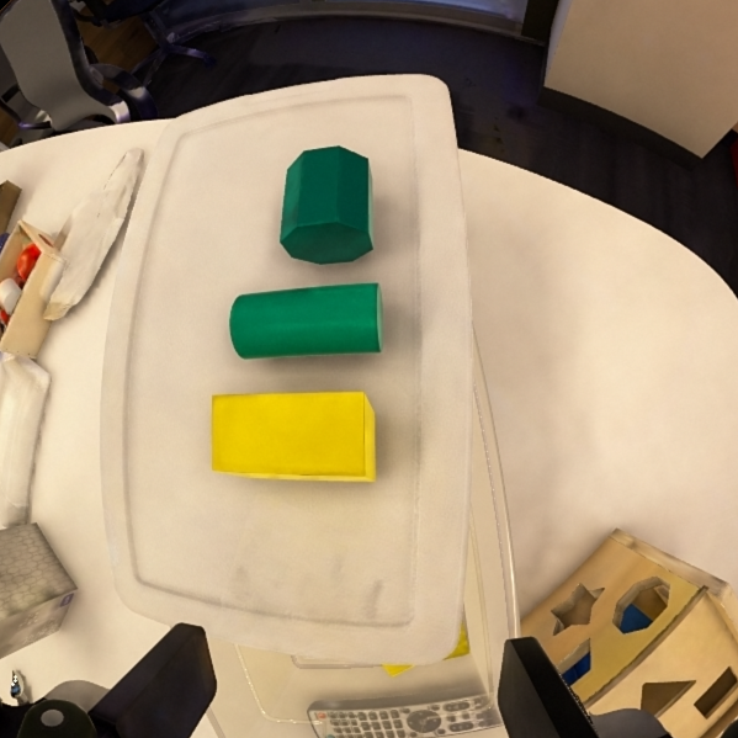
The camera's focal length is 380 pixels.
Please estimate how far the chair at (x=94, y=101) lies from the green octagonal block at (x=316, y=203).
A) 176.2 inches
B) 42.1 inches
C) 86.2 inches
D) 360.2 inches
B
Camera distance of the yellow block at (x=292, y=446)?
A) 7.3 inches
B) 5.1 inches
B
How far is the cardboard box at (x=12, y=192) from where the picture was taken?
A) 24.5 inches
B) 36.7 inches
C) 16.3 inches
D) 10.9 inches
C
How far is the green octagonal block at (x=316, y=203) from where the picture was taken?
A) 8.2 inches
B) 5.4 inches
B
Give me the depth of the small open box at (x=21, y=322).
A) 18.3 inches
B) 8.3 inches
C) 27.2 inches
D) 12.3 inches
D
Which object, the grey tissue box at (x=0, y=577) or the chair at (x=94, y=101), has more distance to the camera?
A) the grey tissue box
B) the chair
B
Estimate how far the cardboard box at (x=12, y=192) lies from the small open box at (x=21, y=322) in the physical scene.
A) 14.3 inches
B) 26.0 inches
A
